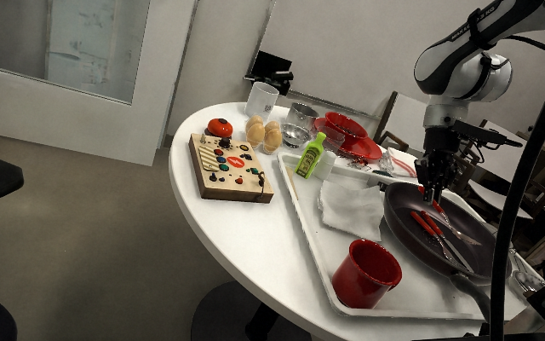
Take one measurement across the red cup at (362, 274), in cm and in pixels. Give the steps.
True span ≈ 11.3 cm
Opposite edges: (339, 298), (387, 250)
Apparent span = √((387 - 339)² + (298 - 250)²) = 68 px
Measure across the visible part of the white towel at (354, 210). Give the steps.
True span ≈ 13.9 cm
Opposite edges: (318, 207), (383, 214)
Apparent span = √((383 - 318)² + (214 - 207)²) = 65 px
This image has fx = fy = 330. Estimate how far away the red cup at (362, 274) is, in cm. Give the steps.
Depth = focal length × true span / apparent span = 330 × 11.3 / 68 = 54.8 cm
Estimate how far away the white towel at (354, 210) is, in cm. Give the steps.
Depth = focal length × true span / apparent span = 330 × 13.9 / 65 = 70.6 cm
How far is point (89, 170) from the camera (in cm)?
161.4
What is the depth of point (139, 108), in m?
1.620
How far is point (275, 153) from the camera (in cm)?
88.5
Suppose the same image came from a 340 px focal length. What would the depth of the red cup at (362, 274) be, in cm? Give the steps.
Depth = focal length × true span / apparent span = 340 × 11.3 / 68 = 56.5 cm
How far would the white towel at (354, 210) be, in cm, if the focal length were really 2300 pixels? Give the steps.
Depth = focal length × true span / apparent span = 2300 × 13.9 / 65 = 491.8 cm
